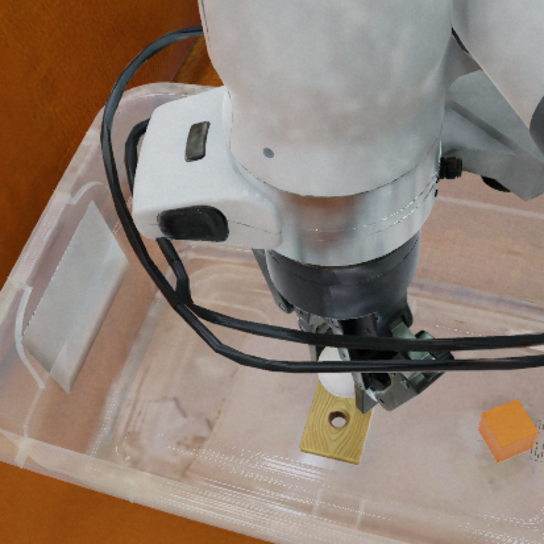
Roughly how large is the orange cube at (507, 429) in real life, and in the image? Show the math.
True span ≈ 3.3 cm
Edges: (484, 440), (531, 420)
Span in the image = sqrt((531 - 484)^2 + (440 - 420)^2) = 51 px
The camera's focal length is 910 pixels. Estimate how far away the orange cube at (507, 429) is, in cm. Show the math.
Distance = focal length * true span / span in the image = 910 * 3.3 / 51 = 58.9 cm
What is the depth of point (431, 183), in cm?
37.2
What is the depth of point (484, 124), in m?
0.407
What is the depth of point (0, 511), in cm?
60.4
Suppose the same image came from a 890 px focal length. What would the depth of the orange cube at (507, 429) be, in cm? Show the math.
Distance = focal length * true span / span in the image = 890 * 3.3 / 51 = 57.6 cm
